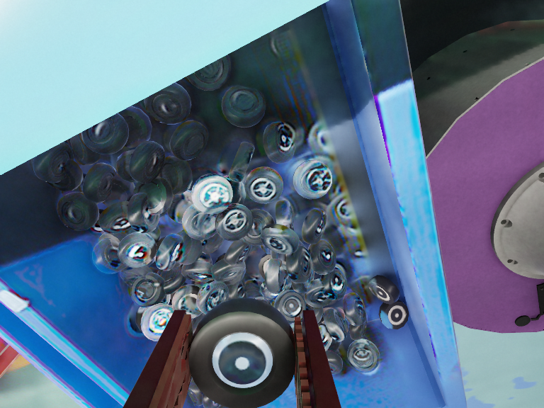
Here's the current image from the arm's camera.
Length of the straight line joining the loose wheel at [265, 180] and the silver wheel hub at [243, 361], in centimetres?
20.3 centimeters
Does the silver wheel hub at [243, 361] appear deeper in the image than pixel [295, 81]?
No
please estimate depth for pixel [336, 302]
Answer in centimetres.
40.4 centimeters
